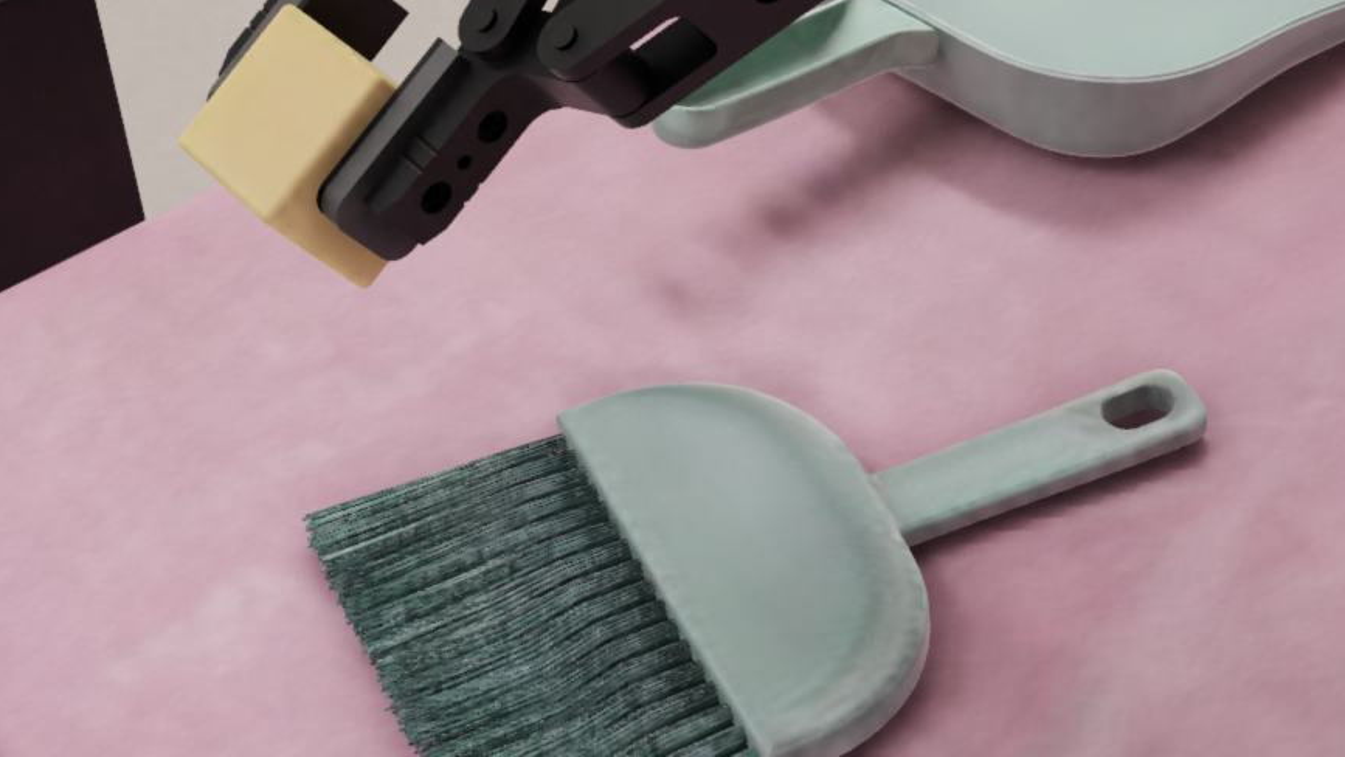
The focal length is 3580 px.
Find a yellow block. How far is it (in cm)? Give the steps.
Pixel: (315, 106)
Edge pixels: (265, 223), (384, 72)
Size in the image = sqrt((384 - 265)**2 + (223 - 72)**2) = 192 px
Actual size ~ 3.4 cm
Distance from the camera = focal length * actual size / size in the image = 3580 * 3.4 / 192 = 63.4 cm
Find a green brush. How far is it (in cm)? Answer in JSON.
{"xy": [549, 630], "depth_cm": 76.6}
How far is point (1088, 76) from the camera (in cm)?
85.7
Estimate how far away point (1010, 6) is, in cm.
93.6
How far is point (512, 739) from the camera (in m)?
0.745
